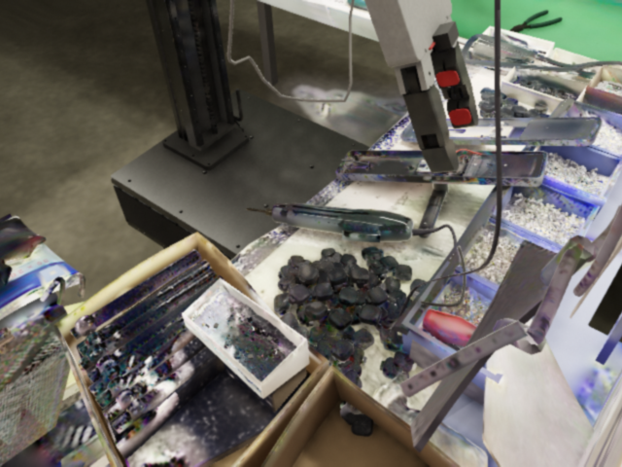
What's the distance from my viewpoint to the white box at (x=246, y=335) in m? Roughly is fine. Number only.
0.74
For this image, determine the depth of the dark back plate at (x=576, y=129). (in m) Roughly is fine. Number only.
0.96
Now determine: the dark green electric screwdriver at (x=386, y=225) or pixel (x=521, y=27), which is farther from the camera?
pixel (x=521, y=27)
